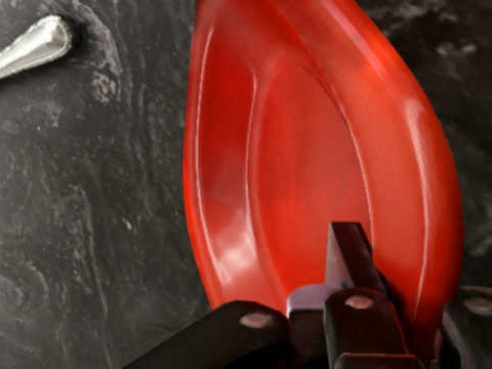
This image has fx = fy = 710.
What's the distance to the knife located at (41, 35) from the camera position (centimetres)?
37.2 cm
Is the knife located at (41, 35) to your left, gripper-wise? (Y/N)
Y
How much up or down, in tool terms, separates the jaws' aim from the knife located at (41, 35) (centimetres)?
Up 2.2 cm
